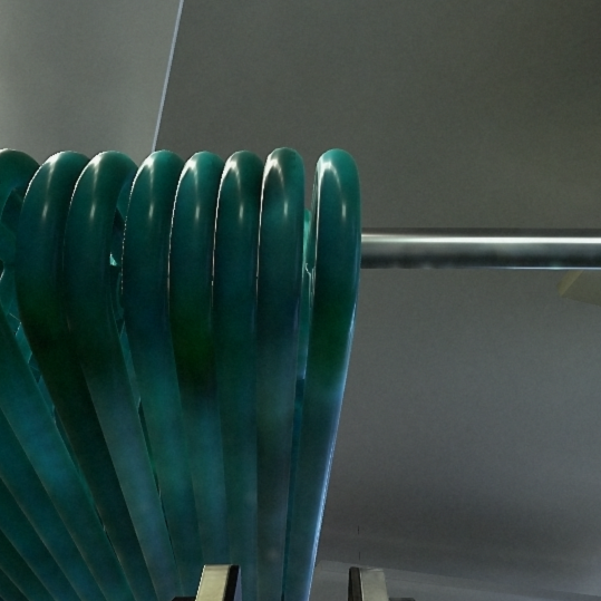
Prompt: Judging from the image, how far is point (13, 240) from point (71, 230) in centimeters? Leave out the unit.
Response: 7.4

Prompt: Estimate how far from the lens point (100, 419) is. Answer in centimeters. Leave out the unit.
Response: 15.8

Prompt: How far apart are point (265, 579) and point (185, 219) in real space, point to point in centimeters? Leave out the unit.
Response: 15.1

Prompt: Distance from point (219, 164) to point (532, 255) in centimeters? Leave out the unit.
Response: 30.4

